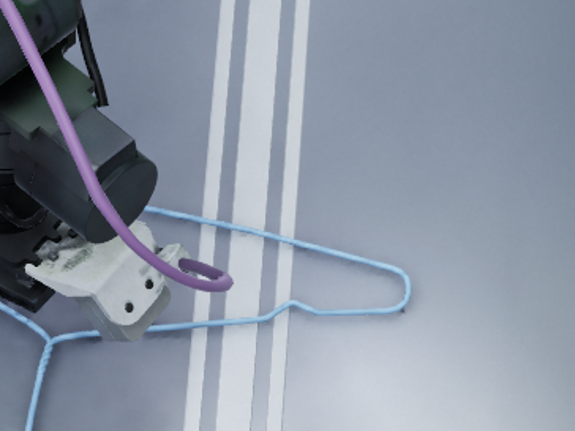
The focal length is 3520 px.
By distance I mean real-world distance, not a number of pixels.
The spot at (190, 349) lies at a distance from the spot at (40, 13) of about 31 centimetres.
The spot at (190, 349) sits 212 centimetres from the camera.
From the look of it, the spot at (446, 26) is 229 centimetres from the camera.
